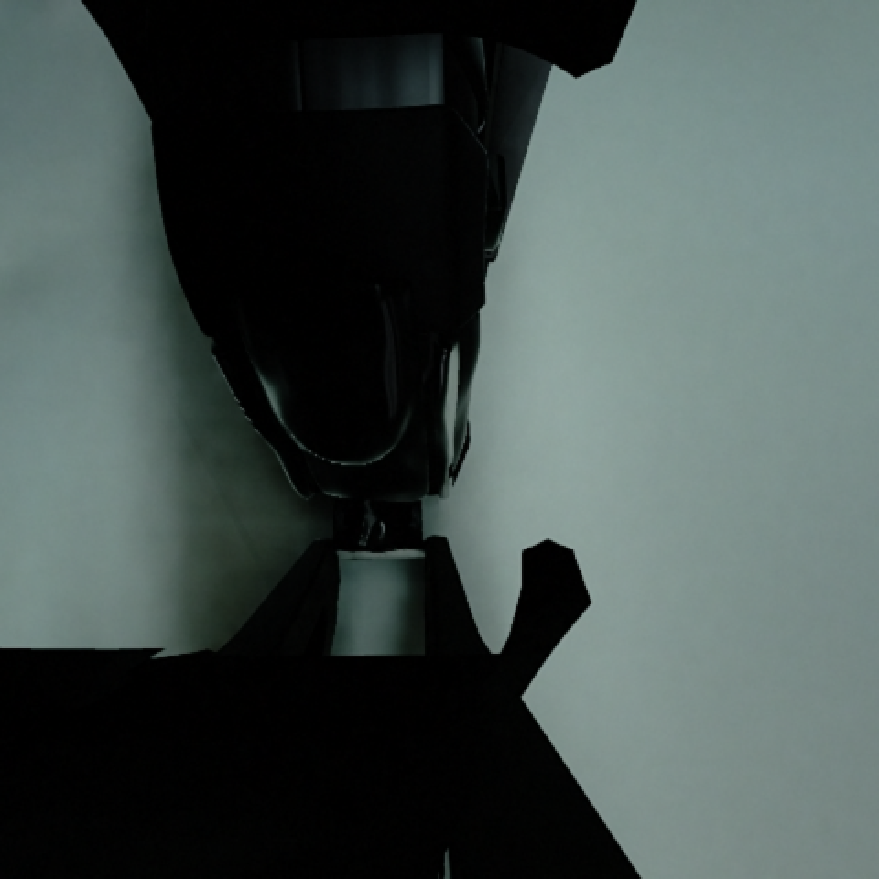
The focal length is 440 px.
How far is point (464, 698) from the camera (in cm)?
1.7
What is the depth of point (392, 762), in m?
0.017
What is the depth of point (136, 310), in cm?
13.3
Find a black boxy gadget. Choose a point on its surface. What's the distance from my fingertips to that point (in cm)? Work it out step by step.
Where the fingertips would meet: at (381, 553), depth ~ 11.1 cm
Black boxy gadget: at (257, 154), depth ~ 5.1 cm
Forward = object depth - fingertip depth = 5.1 - 11.1 = -6.0 cm
Right of the fingertips ~ -0.8 cm
Down from the fingertips ~ -6.1 cm
Distance = sqrt(forward**2 + right**2 + down**2) = sqrt((-6.0)**2 + (-0.8)**2 + (-6.1)**2) = 8.6 cm
